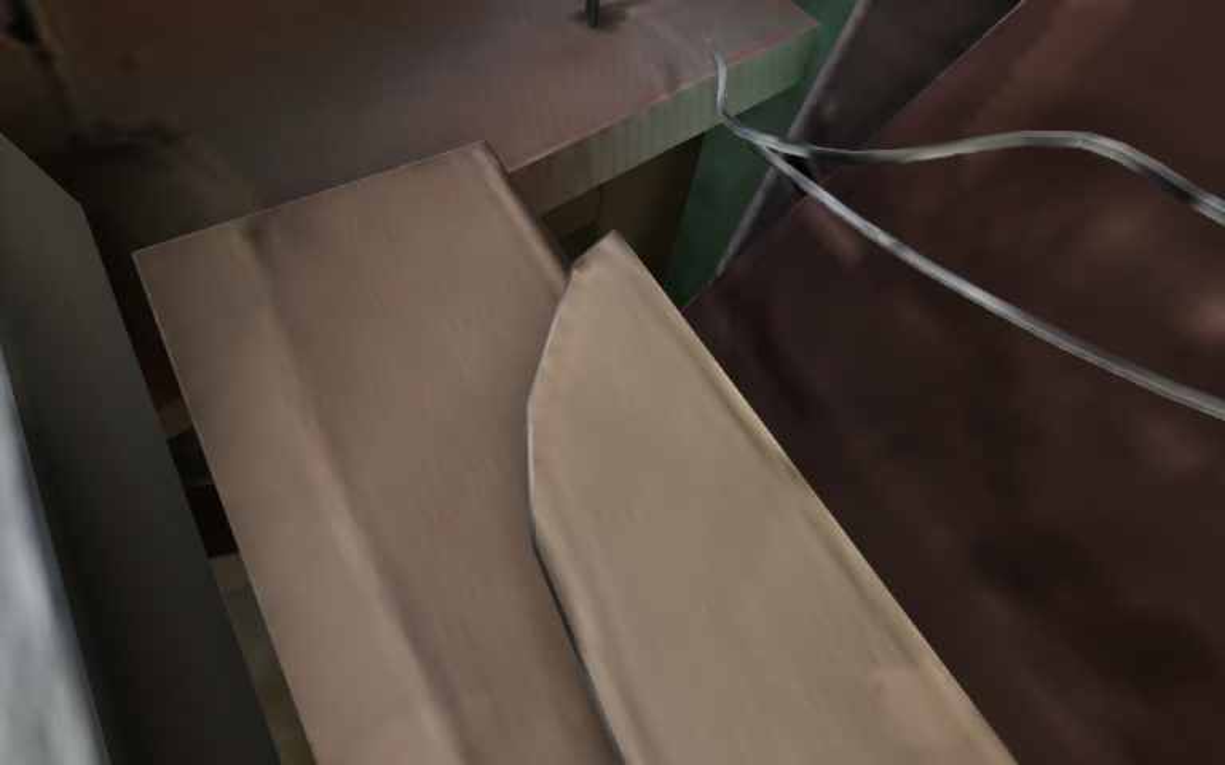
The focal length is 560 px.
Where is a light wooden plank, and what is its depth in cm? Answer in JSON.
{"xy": [701, 501], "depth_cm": 7.5}
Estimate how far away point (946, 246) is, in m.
0.10
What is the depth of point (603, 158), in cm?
14.1
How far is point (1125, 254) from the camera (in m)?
0.08
